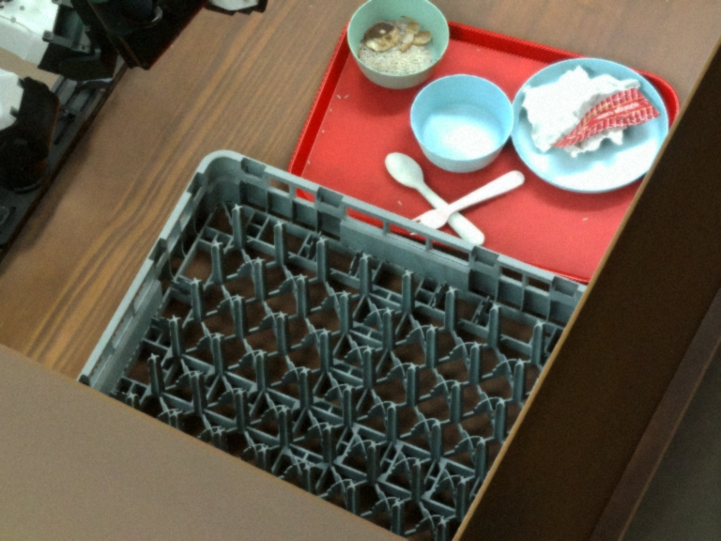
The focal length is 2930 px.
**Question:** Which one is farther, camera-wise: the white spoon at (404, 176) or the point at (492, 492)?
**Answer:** the white spoon at (404, 176)

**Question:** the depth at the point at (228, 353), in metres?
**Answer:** 3.29 meters

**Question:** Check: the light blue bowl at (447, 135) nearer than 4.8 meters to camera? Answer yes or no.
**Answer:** yes

